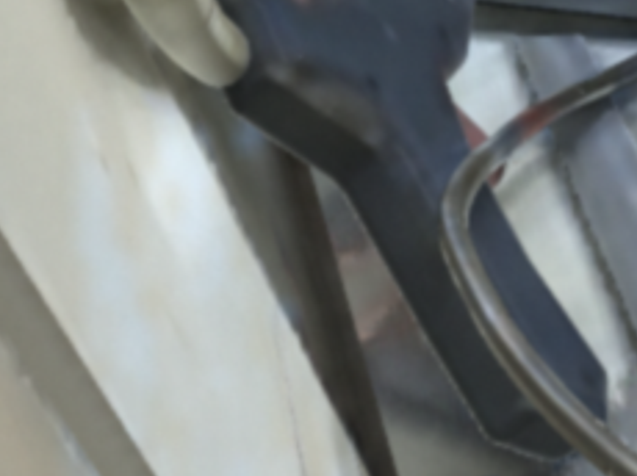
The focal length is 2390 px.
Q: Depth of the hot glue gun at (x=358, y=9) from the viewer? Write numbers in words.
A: Seventeen inches
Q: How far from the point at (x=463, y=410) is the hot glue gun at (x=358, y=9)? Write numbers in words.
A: Three inches
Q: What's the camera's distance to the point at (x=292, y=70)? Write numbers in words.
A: Sixteen inches
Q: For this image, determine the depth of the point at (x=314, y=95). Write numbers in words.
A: Sixteen inches
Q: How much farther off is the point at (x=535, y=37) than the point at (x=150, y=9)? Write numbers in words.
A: Seven inches
